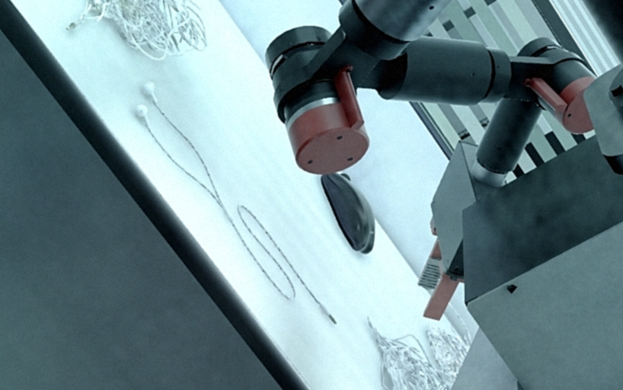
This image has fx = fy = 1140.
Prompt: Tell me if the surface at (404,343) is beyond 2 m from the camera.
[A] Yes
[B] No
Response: B

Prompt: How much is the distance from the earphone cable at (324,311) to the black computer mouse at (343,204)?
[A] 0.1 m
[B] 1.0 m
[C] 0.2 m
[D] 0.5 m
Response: C

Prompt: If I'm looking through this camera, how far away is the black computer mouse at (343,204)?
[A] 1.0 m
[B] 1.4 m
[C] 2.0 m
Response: B

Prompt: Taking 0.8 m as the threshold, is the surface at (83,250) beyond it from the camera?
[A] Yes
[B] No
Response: A

